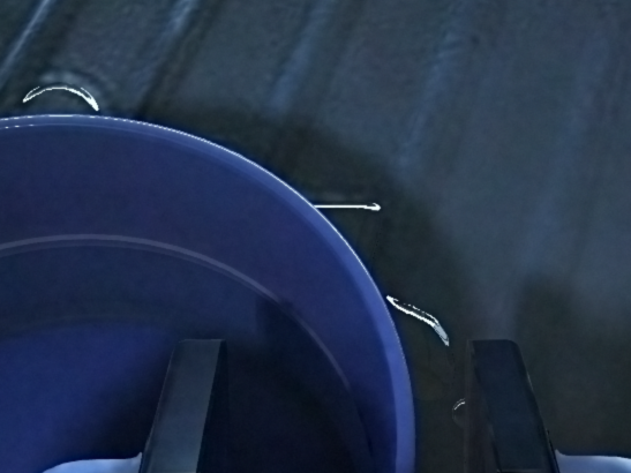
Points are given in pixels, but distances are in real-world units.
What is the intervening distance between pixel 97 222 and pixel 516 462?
9.6cm

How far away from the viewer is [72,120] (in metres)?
0.203

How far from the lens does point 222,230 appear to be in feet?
0.688

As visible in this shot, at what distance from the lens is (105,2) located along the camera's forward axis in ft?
0.941

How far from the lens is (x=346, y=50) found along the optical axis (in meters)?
0.274

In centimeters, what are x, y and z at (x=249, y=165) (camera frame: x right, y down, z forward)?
(-1.0, -1.0, 19.6)

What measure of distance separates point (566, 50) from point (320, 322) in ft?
0.317

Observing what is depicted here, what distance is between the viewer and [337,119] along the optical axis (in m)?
0.264

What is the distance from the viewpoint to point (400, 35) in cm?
27.5

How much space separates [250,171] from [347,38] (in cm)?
8.8

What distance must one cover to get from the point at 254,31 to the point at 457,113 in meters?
0.048

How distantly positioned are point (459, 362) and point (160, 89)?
8.5 centimetres

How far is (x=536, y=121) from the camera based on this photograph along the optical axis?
0.853 feet

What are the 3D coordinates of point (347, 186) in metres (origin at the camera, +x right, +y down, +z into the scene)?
(0.006, -0.009, 0.254)

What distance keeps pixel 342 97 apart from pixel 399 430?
0.362 ft

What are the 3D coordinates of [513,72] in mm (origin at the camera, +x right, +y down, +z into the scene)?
(39, -33, 268)

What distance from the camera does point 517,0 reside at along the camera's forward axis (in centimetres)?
27.9

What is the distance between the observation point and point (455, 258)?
0.798 feet
